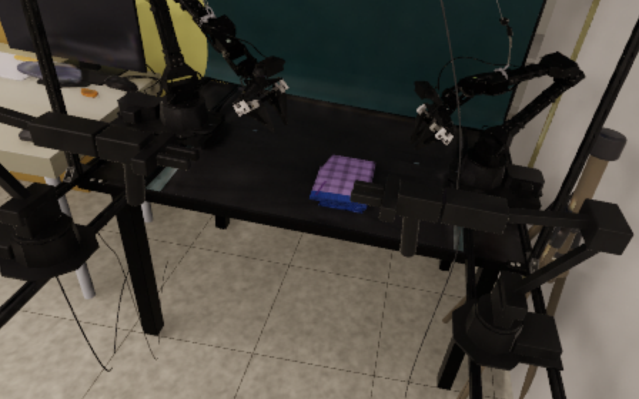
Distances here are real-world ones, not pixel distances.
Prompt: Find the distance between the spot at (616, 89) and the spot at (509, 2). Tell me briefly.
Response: Estimated: 755 mm.

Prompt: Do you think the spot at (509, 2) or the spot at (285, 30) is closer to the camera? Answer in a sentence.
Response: The nearer one is the spot at (509, 2).

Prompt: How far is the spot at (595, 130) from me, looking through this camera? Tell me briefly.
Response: About 822 mm.

